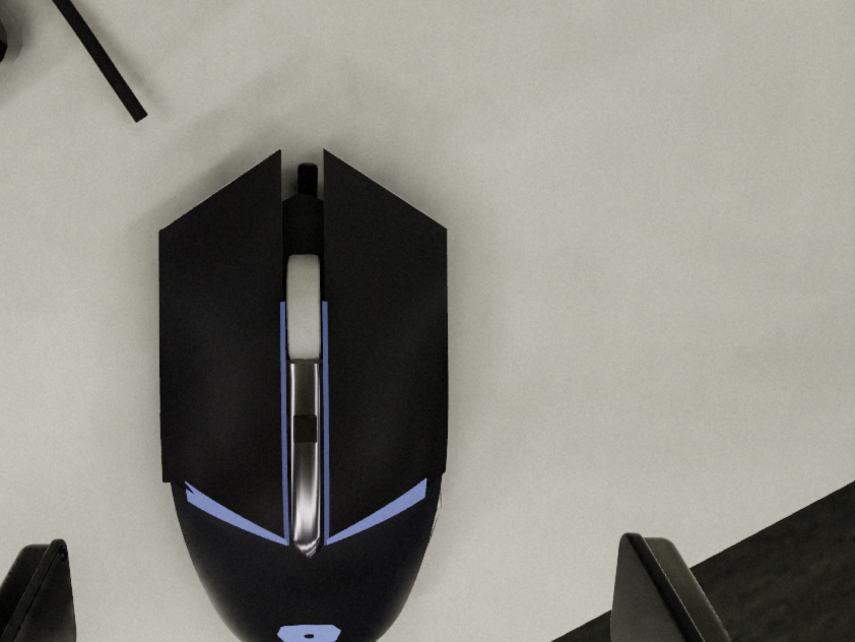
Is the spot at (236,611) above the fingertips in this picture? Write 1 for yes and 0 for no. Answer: 0.
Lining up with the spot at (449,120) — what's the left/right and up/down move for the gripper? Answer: Adjust 2.3 centimetres right and 6.4 centimetres up.
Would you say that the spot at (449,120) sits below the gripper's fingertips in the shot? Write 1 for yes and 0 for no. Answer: 0.
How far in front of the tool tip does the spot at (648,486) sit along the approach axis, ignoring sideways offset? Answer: 6.7 centimetres from the fingertips.
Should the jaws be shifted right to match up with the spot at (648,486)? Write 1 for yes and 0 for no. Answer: 1
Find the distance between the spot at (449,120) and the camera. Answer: Approximately 19.8 centimetres.
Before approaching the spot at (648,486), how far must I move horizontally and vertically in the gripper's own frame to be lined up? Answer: Shift 7.7 centimetres right and 2.8 centimetres down.
